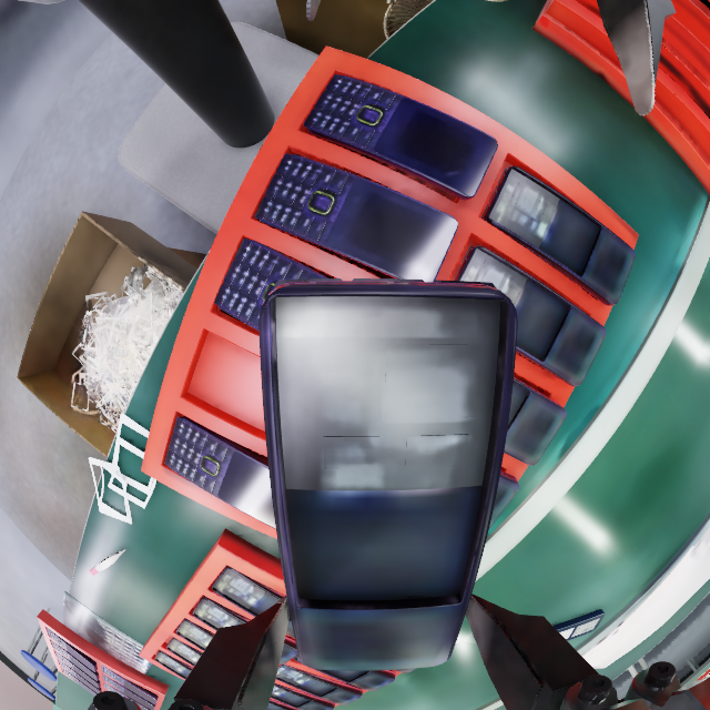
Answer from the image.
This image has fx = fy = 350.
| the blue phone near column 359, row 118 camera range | 202 mm |
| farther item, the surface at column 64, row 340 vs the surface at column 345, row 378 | The surface at column 64, row 340 |
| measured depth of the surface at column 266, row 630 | 64 mm |
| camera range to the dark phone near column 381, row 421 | 74 mm |
